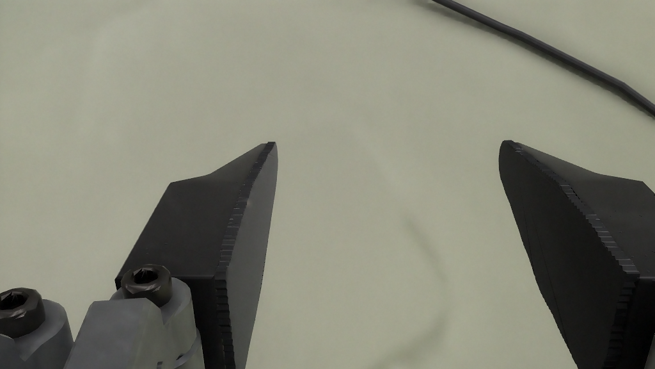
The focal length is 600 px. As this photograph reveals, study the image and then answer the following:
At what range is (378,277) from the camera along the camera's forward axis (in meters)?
0.252

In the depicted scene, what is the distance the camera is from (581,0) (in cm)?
30.2

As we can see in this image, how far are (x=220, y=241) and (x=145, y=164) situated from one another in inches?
7.85

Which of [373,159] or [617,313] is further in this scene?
[373,159]

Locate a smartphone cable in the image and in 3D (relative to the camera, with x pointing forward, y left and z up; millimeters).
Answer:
(598, 74), at (283, -128, 52)

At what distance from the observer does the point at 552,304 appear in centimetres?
9.6

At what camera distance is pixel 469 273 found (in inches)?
10.00

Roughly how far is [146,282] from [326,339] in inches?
7.28

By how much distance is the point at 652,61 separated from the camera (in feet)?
0.956

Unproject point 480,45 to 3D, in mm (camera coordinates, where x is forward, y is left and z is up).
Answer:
(292, -74, 67)

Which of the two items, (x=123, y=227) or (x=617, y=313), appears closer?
(x=617, y=313)

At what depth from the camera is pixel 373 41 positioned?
11.44 inches

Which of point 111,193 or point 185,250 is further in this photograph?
point 111,193

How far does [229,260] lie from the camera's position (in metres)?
0.076

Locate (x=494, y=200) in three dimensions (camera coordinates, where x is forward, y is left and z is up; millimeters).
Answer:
(265, -74, -7)

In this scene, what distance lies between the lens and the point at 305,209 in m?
0.261

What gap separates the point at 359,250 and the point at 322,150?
4.9 centimetres

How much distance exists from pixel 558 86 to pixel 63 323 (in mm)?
268
